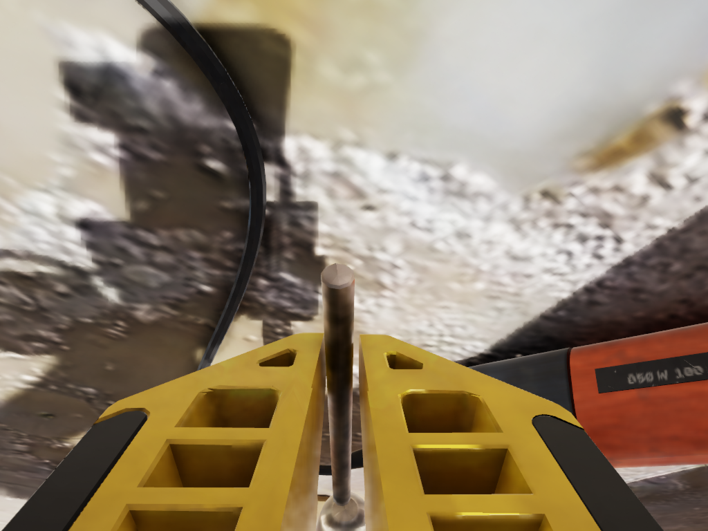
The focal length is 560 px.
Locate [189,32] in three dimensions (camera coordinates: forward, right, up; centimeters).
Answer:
(15.5, -4.6, 6.5)

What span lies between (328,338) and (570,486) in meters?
0.042

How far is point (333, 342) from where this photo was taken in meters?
0.087

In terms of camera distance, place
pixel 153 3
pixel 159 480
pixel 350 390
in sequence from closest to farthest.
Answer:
pixel 159 480 < pixel 350 390 < pixel 153 3

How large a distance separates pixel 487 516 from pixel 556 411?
0.073 feet

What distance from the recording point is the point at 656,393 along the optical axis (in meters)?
0.242

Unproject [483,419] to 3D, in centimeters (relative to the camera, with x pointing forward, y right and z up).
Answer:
(7.3, 1.7, -2.0)

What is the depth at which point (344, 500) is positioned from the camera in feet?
0.482

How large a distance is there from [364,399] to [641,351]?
0.697 feet

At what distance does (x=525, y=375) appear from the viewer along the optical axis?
0.919ft

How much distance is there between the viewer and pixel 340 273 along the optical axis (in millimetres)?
78

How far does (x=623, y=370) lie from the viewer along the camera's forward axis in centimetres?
25.4

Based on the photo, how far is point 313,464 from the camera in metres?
0.082

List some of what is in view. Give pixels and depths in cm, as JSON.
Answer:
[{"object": "screwdriver", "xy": [334, 304], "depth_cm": 8.0}, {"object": "black cable", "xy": [213, 74], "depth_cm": 16.5}]

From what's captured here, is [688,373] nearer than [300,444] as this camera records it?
No

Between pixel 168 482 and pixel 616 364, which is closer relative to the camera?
pixel 168 482

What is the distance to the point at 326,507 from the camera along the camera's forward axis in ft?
0.500
